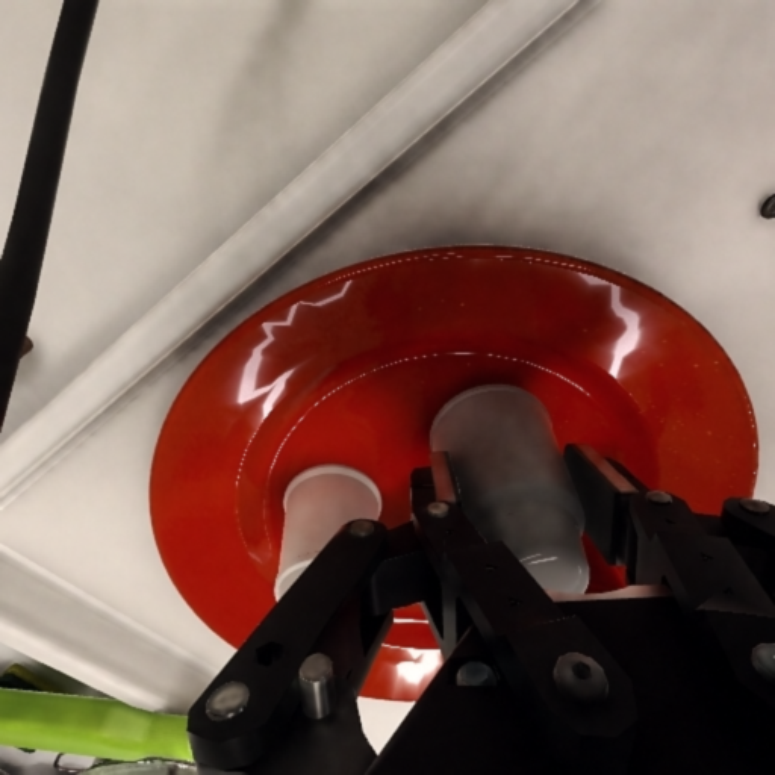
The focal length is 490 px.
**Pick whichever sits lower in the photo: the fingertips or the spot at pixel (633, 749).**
The spot at pixel (633, 749)

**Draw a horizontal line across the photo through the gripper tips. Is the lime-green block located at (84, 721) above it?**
No

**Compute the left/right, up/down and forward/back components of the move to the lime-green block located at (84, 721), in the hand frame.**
Left by 7.9 inches, then down by 6.5 inches, then forward by 1.8 inches

